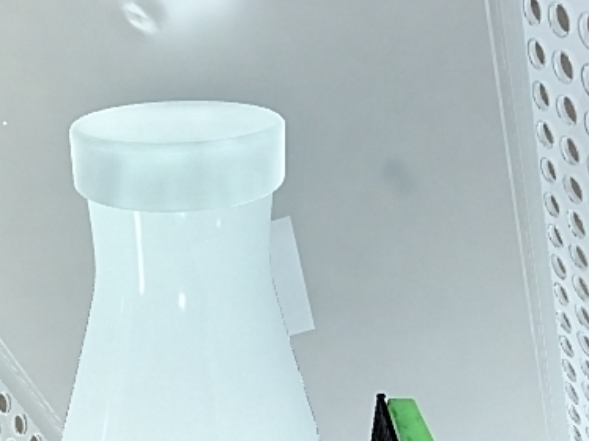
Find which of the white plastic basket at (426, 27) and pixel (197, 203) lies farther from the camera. The farther one is the white plastic basket at (426, 27).
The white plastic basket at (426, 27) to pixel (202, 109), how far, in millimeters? Estimated: 64 millimeters.
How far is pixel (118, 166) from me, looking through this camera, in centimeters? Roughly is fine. 13 centimeters from the camera.
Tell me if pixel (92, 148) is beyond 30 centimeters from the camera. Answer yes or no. no
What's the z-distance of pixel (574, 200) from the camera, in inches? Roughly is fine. That's 7 inches.
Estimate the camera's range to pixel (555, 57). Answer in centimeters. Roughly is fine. Close to 17 centimeters.
